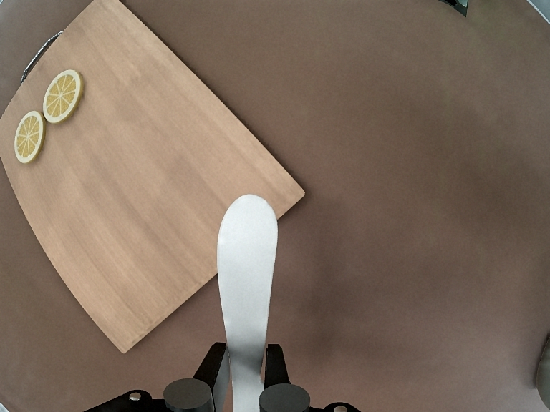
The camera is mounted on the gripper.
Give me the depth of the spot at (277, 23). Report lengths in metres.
Approx. 0.209 metres
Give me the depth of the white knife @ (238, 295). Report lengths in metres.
Approx. 0.114 metres
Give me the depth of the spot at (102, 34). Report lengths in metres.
Approx. 0.194 metres
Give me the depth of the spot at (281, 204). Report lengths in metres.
Approx. 0.201 metres
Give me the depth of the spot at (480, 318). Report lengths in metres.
Approx. 0.221 metres
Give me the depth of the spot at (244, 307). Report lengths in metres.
Approx. 0.114 metres
